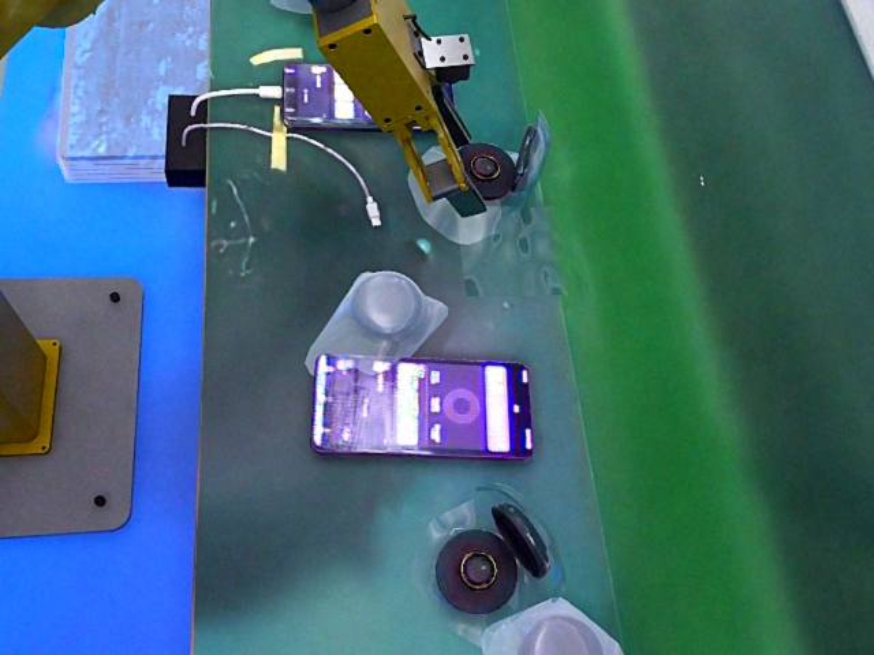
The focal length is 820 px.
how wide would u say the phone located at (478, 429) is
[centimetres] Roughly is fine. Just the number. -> 8
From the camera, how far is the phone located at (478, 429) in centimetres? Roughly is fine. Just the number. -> 62
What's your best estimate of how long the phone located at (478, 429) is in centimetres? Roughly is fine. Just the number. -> 17
